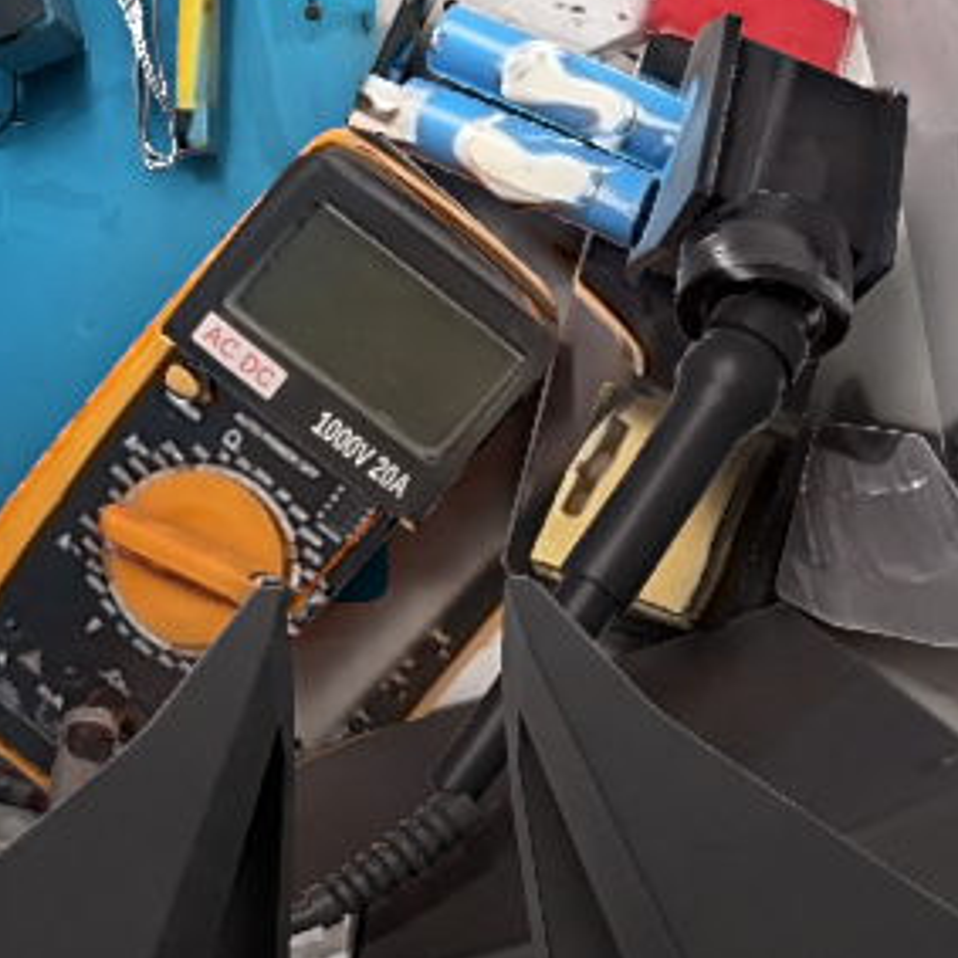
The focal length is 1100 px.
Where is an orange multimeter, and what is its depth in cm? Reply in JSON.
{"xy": [62, 655], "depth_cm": 26.1}
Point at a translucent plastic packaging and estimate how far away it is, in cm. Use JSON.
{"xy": [895, 543], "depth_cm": 27.2}
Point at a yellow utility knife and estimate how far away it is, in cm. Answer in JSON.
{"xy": [191, 133], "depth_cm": 26.5}
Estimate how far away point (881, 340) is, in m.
0.31
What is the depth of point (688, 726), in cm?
24.2
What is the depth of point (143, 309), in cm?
28.6
